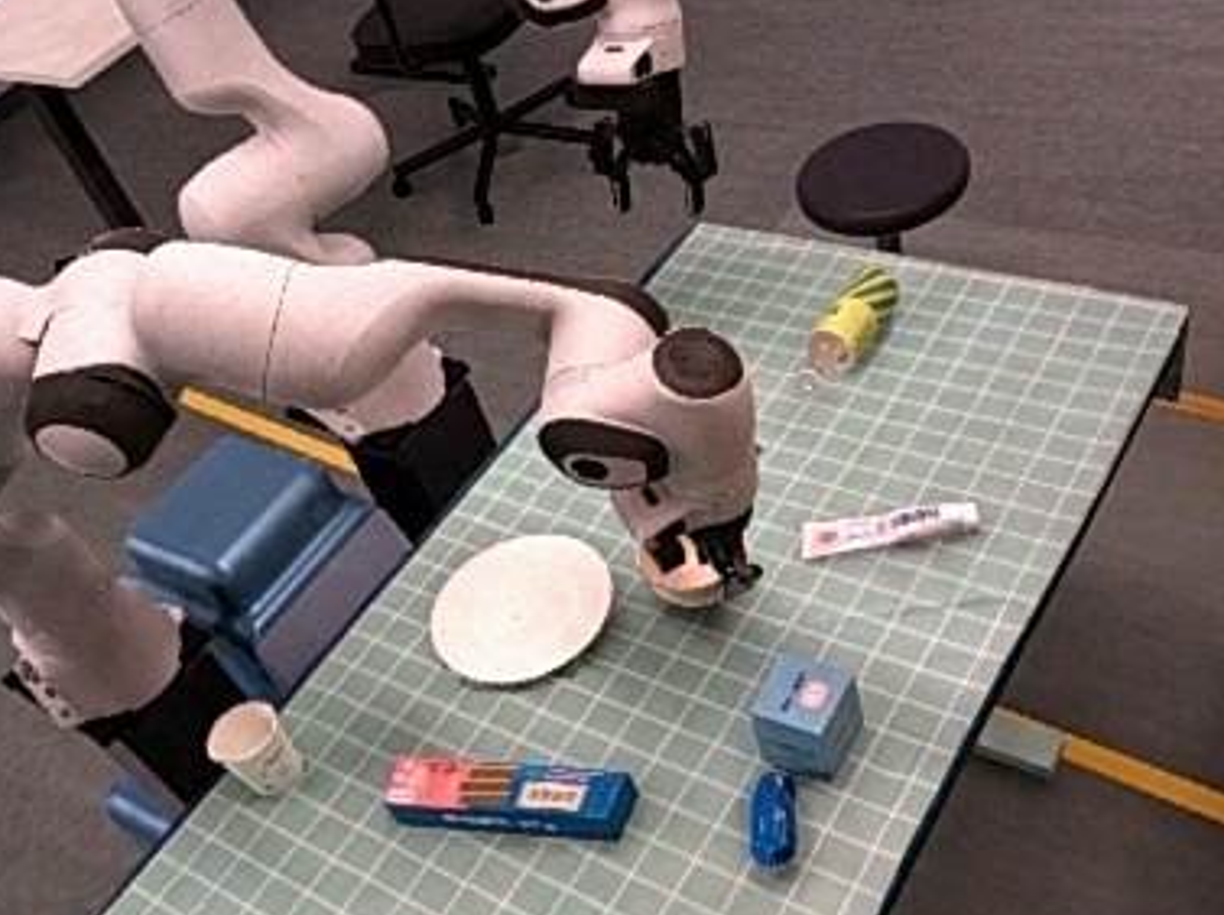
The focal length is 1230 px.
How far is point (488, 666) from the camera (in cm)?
130.7
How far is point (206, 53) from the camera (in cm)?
129.9
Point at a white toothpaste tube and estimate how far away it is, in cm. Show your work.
Location: (881, 533)
Edge pixels: (802, 541), (960, 518)
Apparent span = sqrt((960 - 802)**2 + (541 - 518)**2) = 160 px
Real span ~ 16.7 cm
Depth = focal length * real span / apparent span = 1230 * 16.7 / 160 = 128.4 cm
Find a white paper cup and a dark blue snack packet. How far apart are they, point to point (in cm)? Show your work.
White paper cup: at (248, 734), depth ~ 128.2 cm
Dark blue snack packet: at (784, 841), depth ~ 106.8 cm
Offset across the image ~ 54.0 cm
Depth offset = 128.2 - 106.8 = 21.4 cm
Distance = sqrt(offset across the image**2 + depth offset**2) = sqrt(54.0**2 + 21.4**2) = 58.1 cm
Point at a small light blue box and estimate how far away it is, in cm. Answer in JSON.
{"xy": [806, 725], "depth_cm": 108.6}
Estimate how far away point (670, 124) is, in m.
1.347
